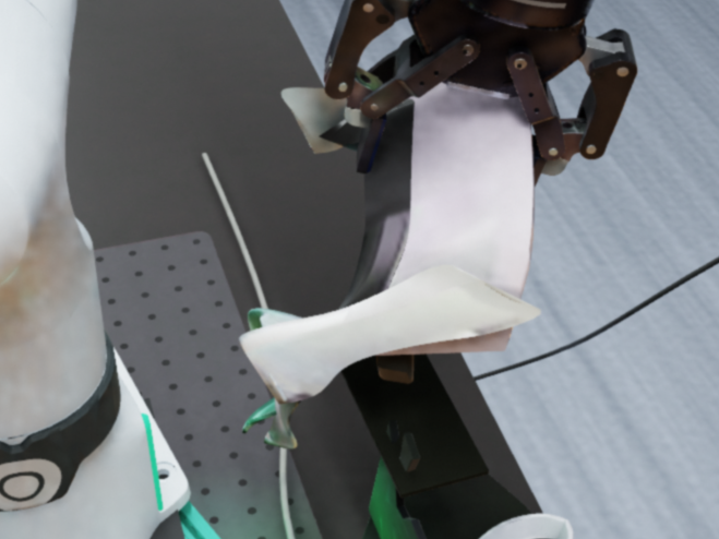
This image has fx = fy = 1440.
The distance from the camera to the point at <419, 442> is 84 cm.
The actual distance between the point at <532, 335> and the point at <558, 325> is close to 5 cm.
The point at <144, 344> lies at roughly 108 cm from the camera.
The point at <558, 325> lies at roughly 235 cm from the camera.
